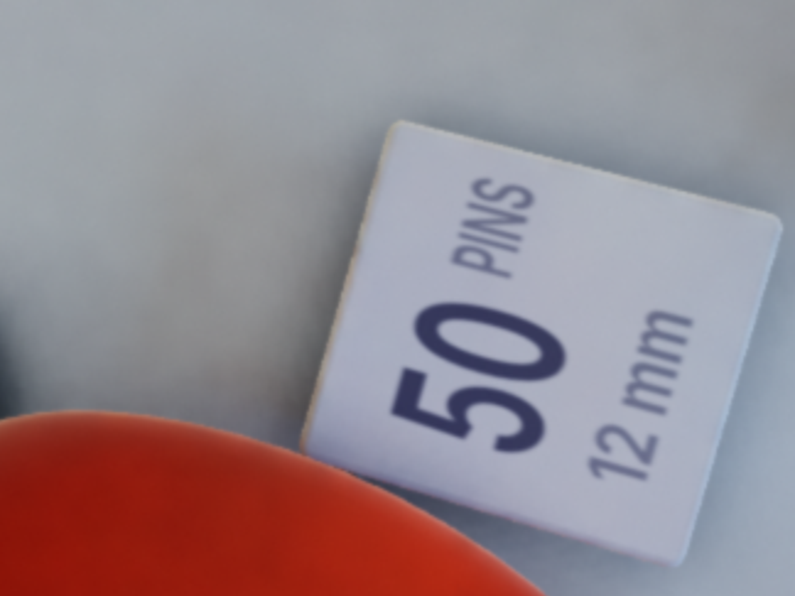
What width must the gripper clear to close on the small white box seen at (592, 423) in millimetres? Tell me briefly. The width of the small white box seen at (592, 423) is 49 millimetres.
